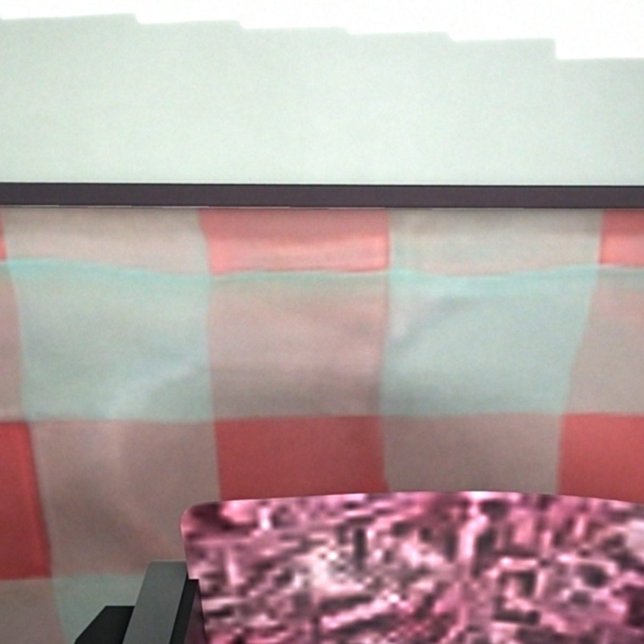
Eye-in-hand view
- distance from the surface at column 402, row 621 to the surface at column 547, row 81 (centimeters): 9.9
- farther one between the surface at column 402, row 621 and the surface at column 507, row 79: surface at column 507, row 79
- the surface at column 131, row 600 depth value (centimeters): 17.0
- the surface at column 538, row 582 distance from viewpoint (centimeters): 8.4
- camera depth of the surface at column 547, row 81 (centimeters): 13.2
